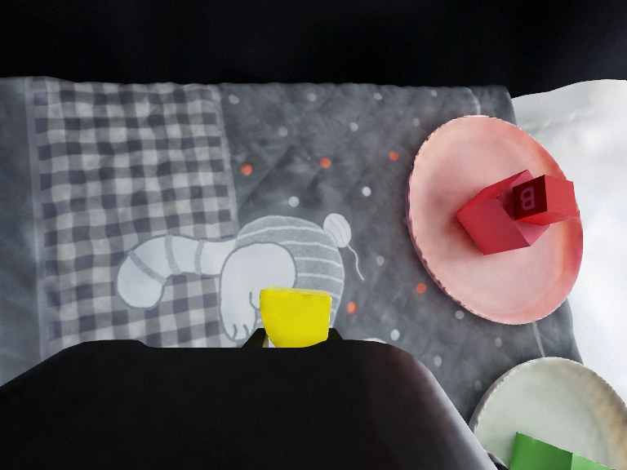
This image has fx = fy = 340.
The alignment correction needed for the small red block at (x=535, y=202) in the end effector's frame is eighteen centimetres right and one centimetre up.
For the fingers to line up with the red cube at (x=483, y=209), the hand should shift sixteen centimetres right.
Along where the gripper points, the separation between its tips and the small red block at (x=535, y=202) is fourteen centimetres.
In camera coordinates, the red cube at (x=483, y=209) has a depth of thirty centimetres.
